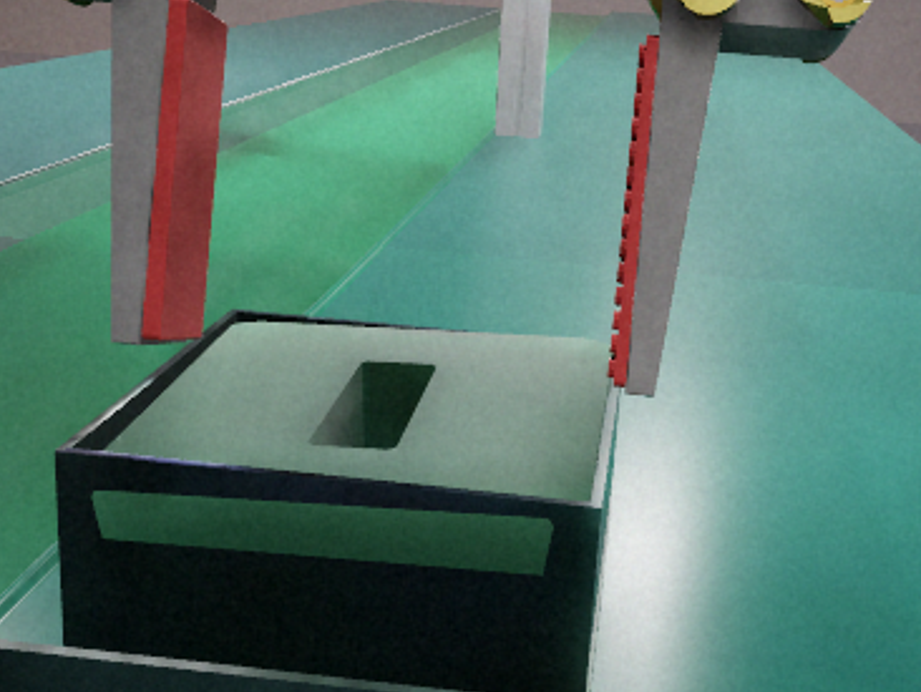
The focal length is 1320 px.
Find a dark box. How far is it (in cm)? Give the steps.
Location: (220, 615)
Edges: (55, 465), (606, 527)
Size in pixels = √((606 - 55)² + (527 - 465)²) = 554 px
Physical size ≈ 10.7 cm
Distance from the camera = focal length · physical size / size in pixels = 1320 · 10.7 / 554 = 25.5 cm
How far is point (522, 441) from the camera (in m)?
0.281
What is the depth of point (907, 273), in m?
0.787
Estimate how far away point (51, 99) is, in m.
1.343
